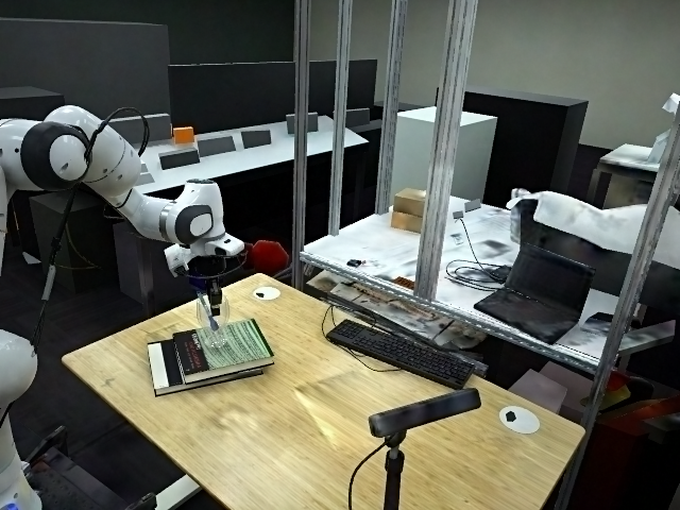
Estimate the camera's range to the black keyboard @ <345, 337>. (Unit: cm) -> I'd estimate 162 cm.
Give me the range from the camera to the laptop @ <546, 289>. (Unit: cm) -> About 190 cm.
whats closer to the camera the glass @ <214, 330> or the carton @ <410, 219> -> The glass is the nearer one.
